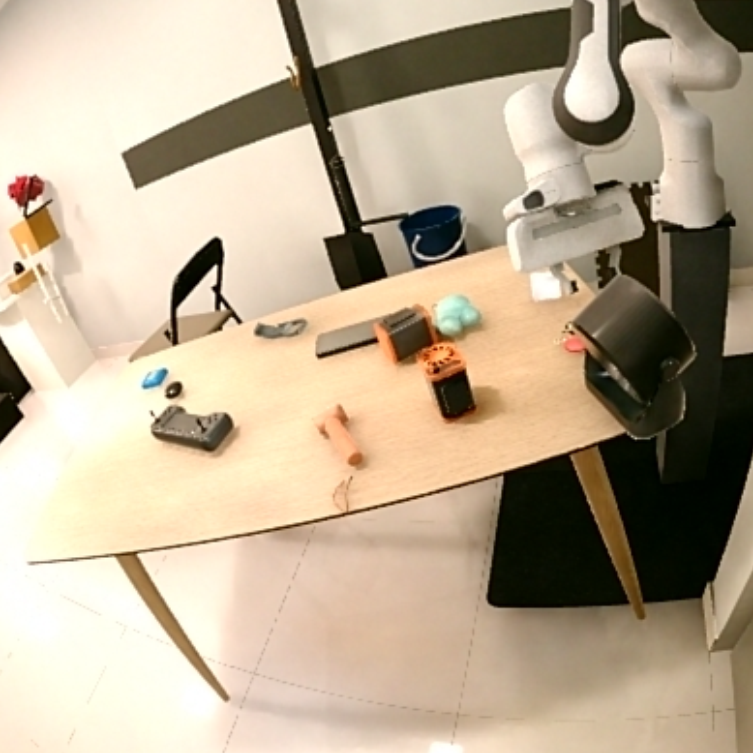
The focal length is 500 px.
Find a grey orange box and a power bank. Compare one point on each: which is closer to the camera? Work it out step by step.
Grey orange box: pixel (403, 337), depth ≈ 88.0 cm
Power bank: pixel (353, 335), depth ≈ 99.9 cm
Compare the depths: 88.0 < 99.9
Closer to the camera: grey orange box
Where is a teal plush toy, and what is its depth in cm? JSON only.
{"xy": [448, 324], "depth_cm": 92.0}
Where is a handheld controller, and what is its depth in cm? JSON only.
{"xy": [171, 428], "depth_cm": 83.2}
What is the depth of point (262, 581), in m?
1.421
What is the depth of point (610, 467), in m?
1.497
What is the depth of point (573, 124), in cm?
53.2
